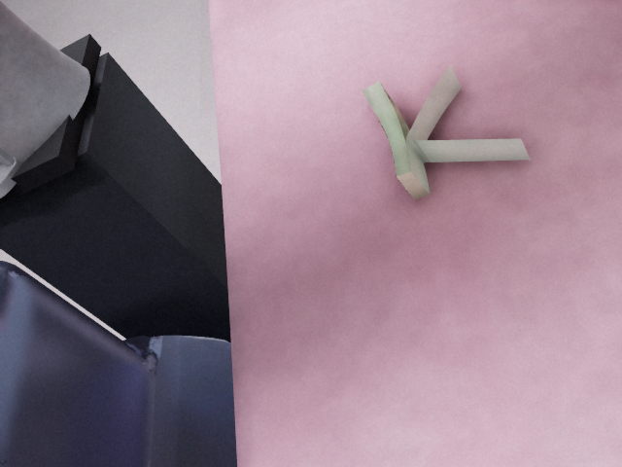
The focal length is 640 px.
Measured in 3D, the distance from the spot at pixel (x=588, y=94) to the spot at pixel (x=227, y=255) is 20.5 cm.
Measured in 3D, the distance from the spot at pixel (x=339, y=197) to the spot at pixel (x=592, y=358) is 15.5 cm.
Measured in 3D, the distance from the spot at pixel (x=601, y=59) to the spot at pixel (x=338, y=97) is 14.9 cm.
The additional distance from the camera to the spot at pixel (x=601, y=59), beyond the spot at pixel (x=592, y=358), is 8.3 cm.
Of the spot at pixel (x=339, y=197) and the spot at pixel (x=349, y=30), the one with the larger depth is the spot at pixel (x=349, y=30).
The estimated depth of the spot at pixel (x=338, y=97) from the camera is 39.9 cm.
